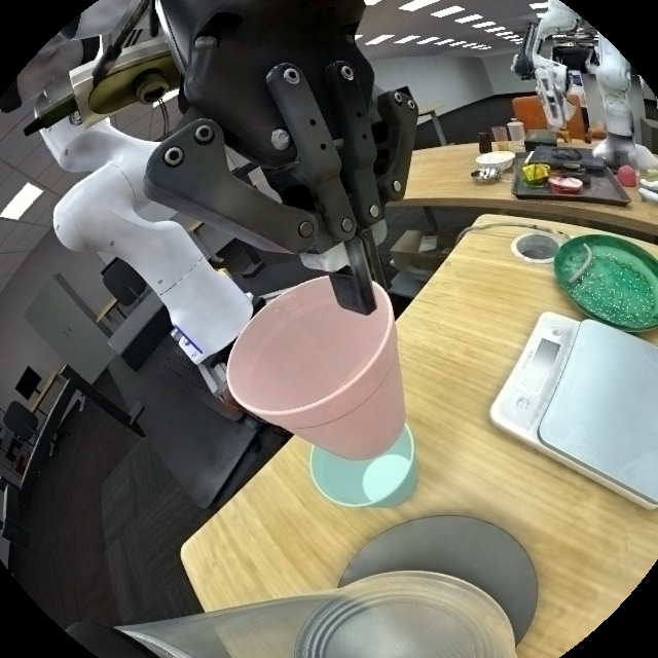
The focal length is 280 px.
> Next, the distance between the white kitchen scale seen at <601, 369> and the surface at <482, 275>. Give it in centimeters.
approx 22.4cm
> Work out how far the surface at <564, 419> is from the surface at <265, 104>. Give it in centimeters.
Roughly 27.4cm.
> depth check: the surface at <482, 275> vs the pink cup seen at <358, 398>, which is farther
I'd go with the surface at <482, 275>.
